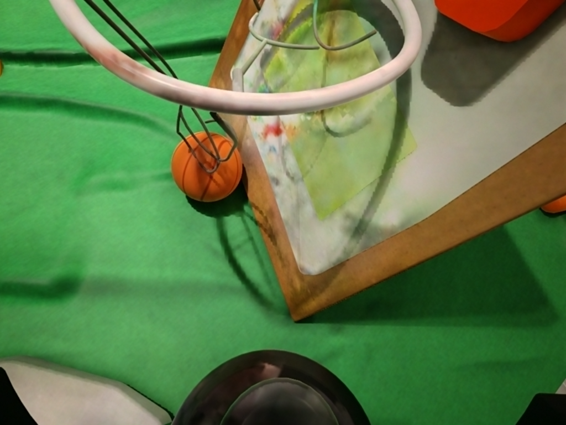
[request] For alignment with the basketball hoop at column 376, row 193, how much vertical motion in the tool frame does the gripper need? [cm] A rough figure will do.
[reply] 8 up
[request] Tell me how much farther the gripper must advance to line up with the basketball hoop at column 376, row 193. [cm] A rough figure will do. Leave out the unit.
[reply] 8
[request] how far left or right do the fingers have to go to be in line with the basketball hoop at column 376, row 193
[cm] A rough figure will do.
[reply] 6 right
